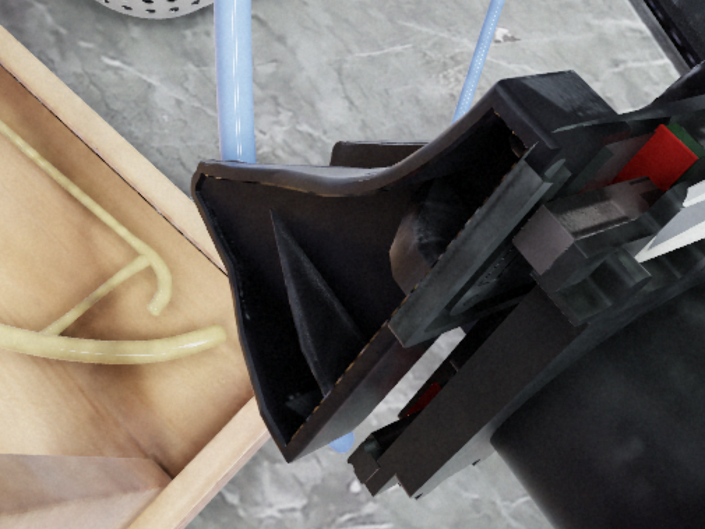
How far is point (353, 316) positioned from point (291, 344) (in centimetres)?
2.4

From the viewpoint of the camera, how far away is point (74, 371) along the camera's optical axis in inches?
14.30

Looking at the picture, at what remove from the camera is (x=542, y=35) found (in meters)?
0.436

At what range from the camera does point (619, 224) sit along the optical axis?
0.407 feet

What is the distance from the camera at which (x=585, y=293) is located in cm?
12.4

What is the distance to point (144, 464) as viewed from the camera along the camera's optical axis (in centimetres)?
32.3

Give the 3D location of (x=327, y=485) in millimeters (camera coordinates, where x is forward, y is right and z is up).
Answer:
(370, -12, -101)

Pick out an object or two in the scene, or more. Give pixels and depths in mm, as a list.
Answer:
- yellow hanger (112,355): 348 mm

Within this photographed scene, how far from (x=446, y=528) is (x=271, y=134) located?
207 millimetres

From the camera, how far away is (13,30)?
406 millimetres

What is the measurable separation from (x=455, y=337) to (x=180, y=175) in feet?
0.513

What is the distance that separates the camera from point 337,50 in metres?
0.422

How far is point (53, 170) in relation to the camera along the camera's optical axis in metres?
0.379

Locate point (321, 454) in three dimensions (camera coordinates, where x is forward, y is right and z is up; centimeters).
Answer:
(37.3, -1.4, -8.7)

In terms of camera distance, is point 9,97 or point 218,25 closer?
point 218,25

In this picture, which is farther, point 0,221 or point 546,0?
point 546,0

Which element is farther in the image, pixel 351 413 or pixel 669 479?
pixel 351 413

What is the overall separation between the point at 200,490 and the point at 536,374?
21.0 centimetres
